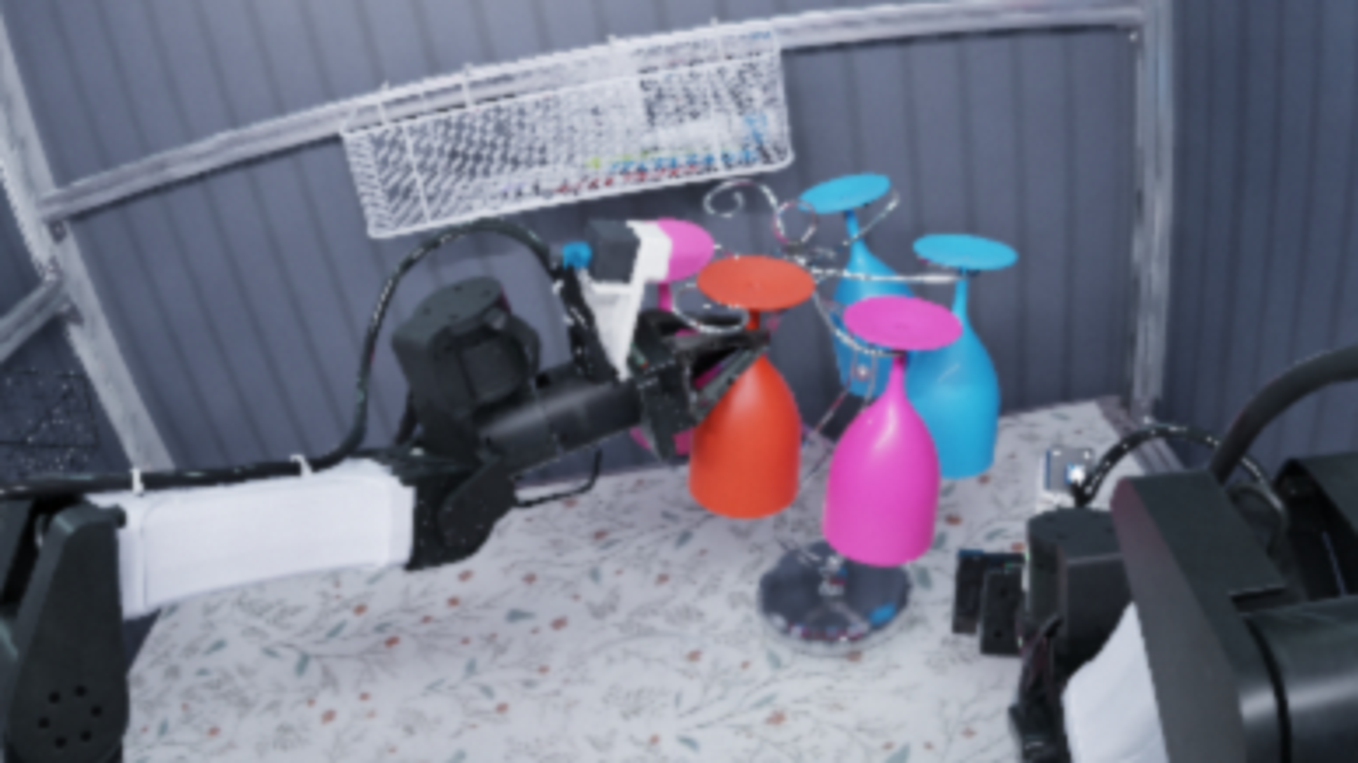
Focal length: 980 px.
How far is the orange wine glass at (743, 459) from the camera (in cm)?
70.1
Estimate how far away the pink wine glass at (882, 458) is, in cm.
65.6
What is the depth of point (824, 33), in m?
0.833
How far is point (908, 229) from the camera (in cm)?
98.2
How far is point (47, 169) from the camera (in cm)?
90.7
